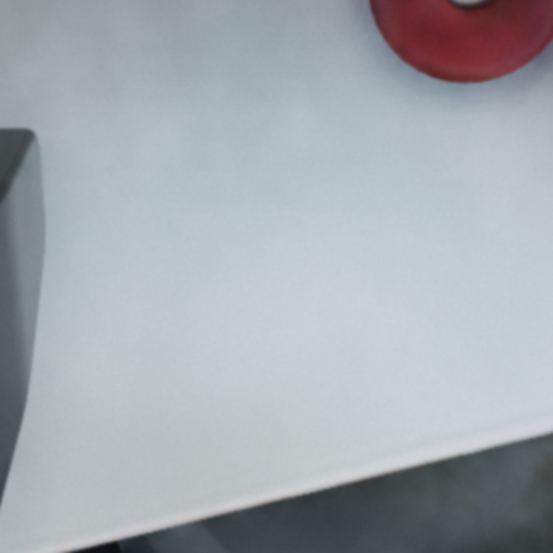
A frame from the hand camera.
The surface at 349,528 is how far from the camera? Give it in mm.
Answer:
The surface at 349,528 appears at a camera distance of 372 mm.
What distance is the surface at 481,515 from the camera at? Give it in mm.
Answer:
The depth of the surface at 481,515 is 358 mm.
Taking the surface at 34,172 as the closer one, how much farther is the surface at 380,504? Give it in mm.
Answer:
The surface at 380,504 sits deeper in the scene than the surface at 34,172, by 259 mm.
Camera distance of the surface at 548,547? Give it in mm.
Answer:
Seen from the camera, the surface at 548,547 lies at a depth of 340 mm.
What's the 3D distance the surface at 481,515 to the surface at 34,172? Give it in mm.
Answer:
The actual distance between the surface at 481,515 and the surface at 34,172 is close to 272 mm.
